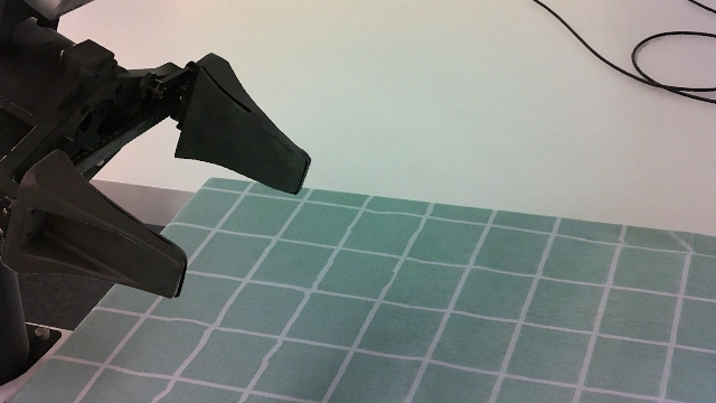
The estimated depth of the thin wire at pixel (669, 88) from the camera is 40.3 inches.
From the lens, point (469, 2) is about 47.7 inches away.
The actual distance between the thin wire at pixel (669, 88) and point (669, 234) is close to 10.9 inches.
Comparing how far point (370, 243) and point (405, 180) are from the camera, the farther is point (405, 180).
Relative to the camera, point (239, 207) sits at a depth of 32.2 inches.
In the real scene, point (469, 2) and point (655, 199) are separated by 15.3 inches, point to point.
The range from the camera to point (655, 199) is 34.6 inches.
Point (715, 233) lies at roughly 33.1 inches from the camera.
